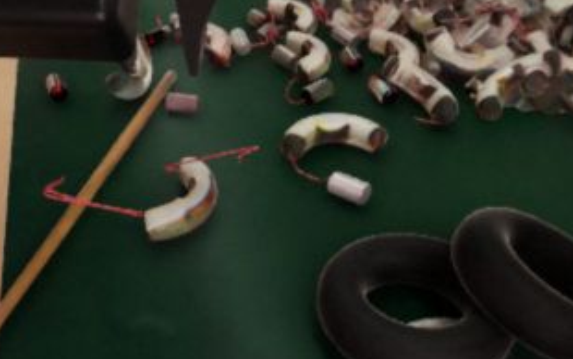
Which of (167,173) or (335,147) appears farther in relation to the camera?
(335,147)

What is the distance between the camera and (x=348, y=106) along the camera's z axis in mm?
402

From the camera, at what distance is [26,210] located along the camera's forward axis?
30.7 centimetres

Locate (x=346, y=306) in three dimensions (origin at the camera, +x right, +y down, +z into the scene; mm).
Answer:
(21, 46, 240)

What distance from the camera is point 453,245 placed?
0.256 metres

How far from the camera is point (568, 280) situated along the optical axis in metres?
0.271

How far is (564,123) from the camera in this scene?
0.399 m

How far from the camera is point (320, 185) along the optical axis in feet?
1.105

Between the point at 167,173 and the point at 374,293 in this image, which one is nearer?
the point at 374,293

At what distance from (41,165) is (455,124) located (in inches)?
9.11

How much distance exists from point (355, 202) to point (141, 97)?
15.7 cm

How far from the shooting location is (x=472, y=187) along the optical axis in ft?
1.125

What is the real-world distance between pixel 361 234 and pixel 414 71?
5.26 inches

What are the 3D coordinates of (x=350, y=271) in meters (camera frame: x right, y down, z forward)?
(0.024, 0.035, 0.257)

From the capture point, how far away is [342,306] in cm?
24.1

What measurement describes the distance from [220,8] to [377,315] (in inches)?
13.42

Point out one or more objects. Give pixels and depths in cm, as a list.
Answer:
- long wooden stick [47, 250]: 27.8 cm
- black ring [346, 276]: 25.4 cm

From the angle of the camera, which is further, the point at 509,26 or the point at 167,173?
the point at 509,26
